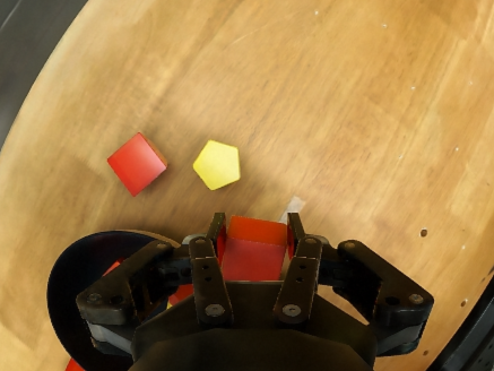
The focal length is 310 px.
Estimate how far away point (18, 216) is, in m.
0.274
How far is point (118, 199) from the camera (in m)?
0.283
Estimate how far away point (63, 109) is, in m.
0.273
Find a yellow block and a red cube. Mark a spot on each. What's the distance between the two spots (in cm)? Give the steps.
Yellow block: at (226, 158), depth: about 24.8 cm
Red cube: at (135, 169), depth: about 25.2 cm
Offset across the image: about 8.0 cm
Depth offset = 25.2 - 24.8 = 0.4 cm
Straight-line distance = sqrt(offset across the image^2 + depth offset^2) = sqrt(8.0^2 + 0.4^2) = 8.0 cm
